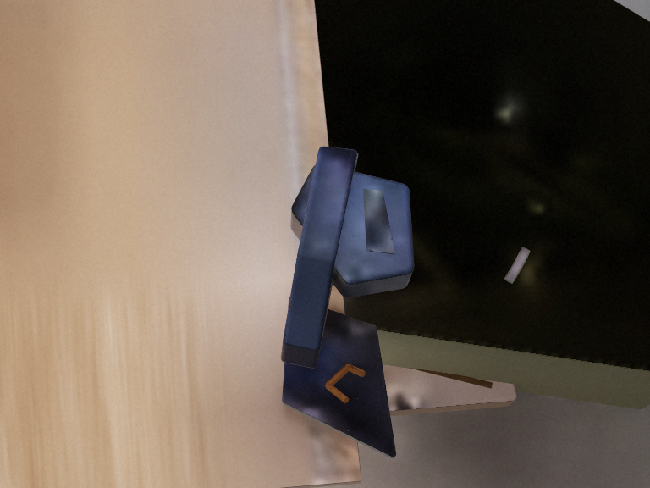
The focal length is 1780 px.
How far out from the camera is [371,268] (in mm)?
770

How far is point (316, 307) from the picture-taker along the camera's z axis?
77.8 cm

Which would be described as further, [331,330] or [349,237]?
[331,330]

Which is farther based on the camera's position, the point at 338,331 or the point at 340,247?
the point at 338,331

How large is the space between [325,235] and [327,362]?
0.078 m

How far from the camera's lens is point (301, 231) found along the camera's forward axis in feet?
2.577

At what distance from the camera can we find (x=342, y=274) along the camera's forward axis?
76.9 centimetres

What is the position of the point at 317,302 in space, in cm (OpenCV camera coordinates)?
(-0.3, 2.6, 77.7)

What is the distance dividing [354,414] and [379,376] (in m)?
0.021

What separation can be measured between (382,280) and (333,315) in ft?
0.188

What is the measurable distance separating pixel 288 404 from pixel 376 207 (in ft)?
0.349

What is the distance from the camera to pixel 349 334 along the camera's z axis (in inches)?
32.44

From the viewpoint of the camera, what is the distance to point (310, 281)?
77.2 centimetres

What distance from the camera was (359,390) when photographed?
81.8 cm

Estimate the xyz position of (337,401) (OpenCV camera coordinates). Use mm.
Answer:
(6, 72, 817)

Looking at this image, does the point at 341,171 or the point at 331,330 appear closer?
the point at 341,171

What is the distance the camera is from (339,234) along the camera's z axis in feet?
2.526
